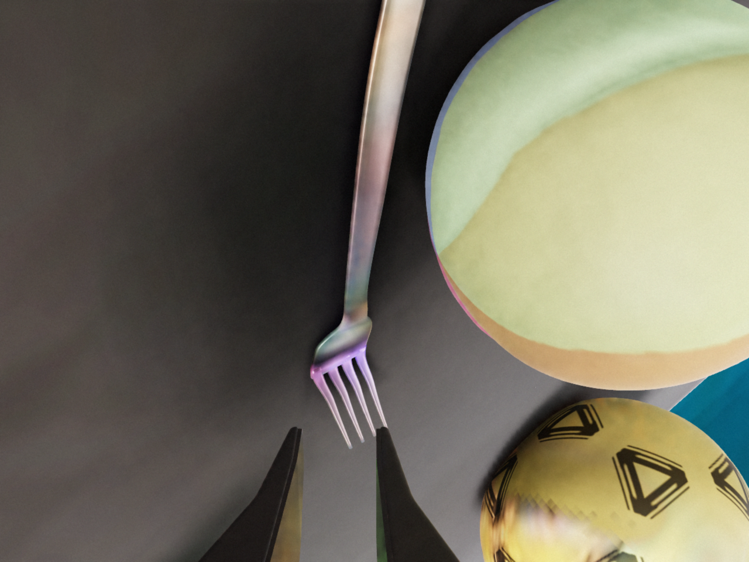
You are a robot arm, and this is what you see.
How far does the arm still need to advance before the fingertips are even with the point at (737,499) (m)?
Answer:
0.182 m.
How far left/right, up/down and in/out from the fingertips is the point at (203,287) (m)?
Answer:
Left by 0.039 m / up by 0.029 m / forward by 0.035 m.
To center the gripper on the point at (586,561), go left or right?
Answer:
Right.
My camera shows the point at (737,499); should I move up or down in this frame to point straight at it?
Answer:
Down.
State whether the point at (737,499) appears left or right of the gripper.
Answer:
Right.
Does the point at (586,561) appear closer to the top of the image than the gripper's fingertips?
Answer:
No.
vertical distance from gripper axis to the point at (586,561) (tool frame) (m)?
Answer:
Down by 0.174 m.
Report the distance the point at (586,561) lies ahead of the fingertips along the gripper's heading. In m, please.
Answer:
0.155 m.
